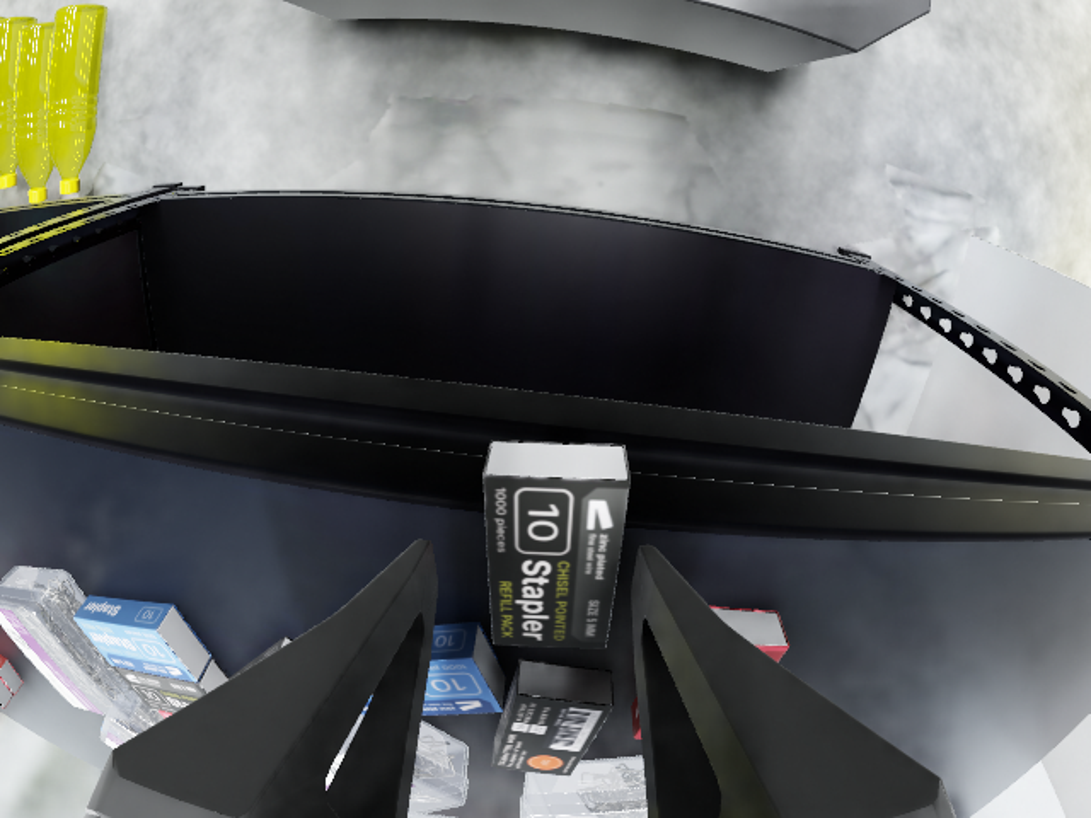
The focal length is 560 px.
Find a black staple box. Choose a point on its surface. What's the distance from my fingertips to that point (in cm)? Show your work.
Where the fingertips would meet: at (534, 566), depth ≈ 11.1 cm
Black staple box: at (539, 549), depth ≈ 11.0 cm
Ahead = object depth − fingertip depth = 11.0 − 11.1 = -0.1 cm
Right of the fingertips ≈ 0.1 cm
Down from the fingertips ≈ -0.4 cm
Total distance = √(ahead² + right² + down²) = √((-0.1)² + 0.1² + (-0.4)²) = 0.4 cm
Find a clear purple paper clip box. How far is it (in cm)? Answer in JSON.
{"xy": [99, 689], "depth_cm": 14.7}
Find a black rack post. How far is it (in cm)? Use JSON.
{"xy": [1004, 358], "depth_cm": 36.8}
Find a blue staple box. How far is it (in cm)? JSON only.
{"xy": [147, 639], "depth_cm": 14.1}
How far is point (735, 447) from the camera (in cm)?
15.7
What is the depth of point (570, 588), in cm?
11.5
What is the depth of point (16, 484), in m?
0.132
